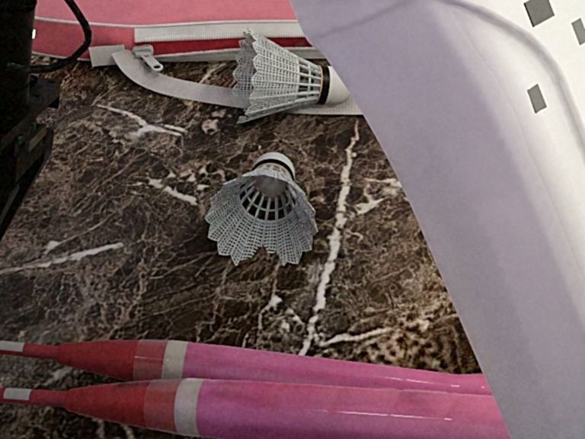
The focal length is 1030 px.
Prompt: Of the two, the surface at (370,316) and the surface at (302,113), which is closest to the camera?
Response: The surface at (370,316).

Prompt: Of the two, the surface at (372,337) and the surface at (29,127), which is closest to the camera?
Response: The surface at (29,127).

Prompt: Of the two, the surface at (379,96) and the white shuttlecock @ (276,167), which is closest to the camera?
Response: The surface at (379,96).

Prompt: Of the two, the surface at (274,273) and the surface at (519,389), which is closest to the camera?
Response: The surface at (519,389).

Prompt: Compute the norm of the vector from the white shuttlecock @ (276,167) to the surface at (519,389).
Response: 38.1cm.

Prompt: Estimate the true distance between the surface at (29,127) and the surface at (370,316).
Response: 20.9cm.

Prompt: Kindly provide the distance between the surface at (274,273) and the surface at (372,337).
Response: 7.2cm.

